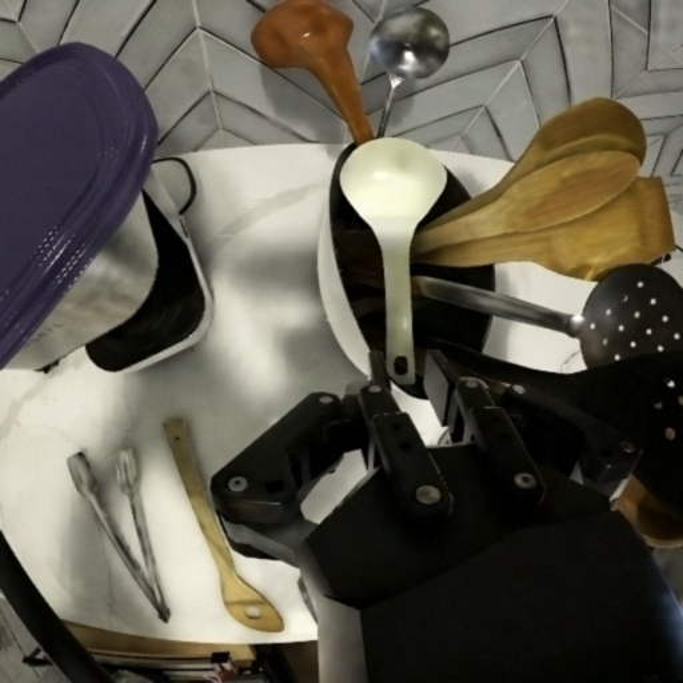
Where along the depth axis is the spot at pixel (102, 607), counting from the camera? 29.1 cm
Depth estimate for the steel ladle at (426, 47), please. 19.4 cm
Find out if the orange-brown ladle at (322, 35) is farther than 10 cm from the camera yes
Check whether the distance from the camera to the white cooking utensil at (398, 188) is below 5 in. no
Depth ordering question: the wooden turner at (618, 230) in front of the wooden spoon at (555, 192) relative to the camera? yes
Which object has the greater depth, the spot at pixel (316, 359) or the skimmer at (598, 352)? the spot at pixel (316, 359)
